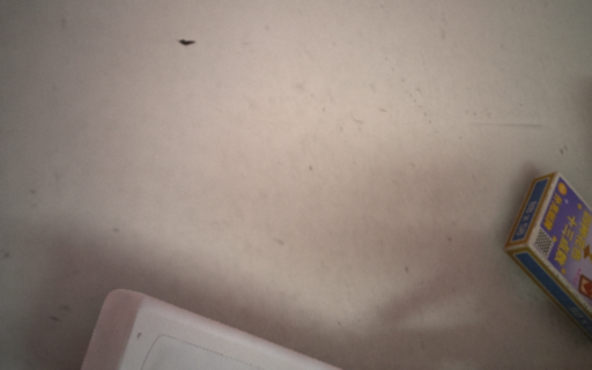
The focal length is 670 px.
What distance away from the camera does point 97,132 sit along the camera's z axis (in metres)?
0.26

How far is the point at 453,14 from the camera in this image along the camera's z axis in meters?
0.40

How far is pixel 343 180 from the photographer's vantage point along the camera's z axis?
324 millimetres

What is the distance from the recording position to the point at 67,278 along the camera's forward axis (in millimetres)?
244

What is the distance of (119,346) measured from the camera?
19.3 cm

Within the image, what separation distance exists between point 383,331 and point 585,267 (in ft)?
0.46

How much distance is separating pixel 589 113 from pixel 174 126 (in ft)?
0.99

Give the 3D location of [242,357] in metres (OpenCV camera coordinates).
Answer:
(-0.017, 0.055, 0.213)

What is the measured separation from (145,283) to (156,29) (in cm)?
11.0

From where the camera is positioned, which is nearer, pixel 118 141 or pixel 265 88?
pixel 118 141

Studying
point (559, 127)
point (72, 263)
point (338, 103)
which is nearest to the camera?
point (72, 263)

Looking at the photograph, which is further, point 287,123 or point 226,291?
point 287,123

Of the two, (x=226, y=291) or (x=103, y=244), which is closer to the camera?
(x=103, y=244)

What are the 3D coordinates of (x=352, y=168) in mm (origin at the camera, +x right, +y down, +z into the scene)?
(27, -8, 329)

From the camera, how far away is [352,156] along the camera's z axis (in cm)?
33.0

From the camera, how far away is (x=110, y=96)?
0.27m

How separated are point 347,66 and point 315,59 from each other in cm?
2.0

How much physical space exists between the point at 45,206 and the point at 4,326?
4.5cm

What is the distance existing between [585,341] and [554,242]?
0.07m

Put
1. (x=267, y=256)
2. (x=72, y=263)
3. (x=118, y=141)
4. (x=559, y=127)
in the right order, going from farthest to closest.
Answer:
(x=559, y=127)
(x=267, y=256)
(x=118, y=141)
(x=72, y=263)

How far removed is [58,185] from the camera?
250 mm

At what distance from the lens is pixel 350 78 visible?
1.127 feet

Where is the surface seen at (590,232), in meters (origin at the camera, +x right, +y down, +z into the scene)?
(0.170, 0.028, 0.387)
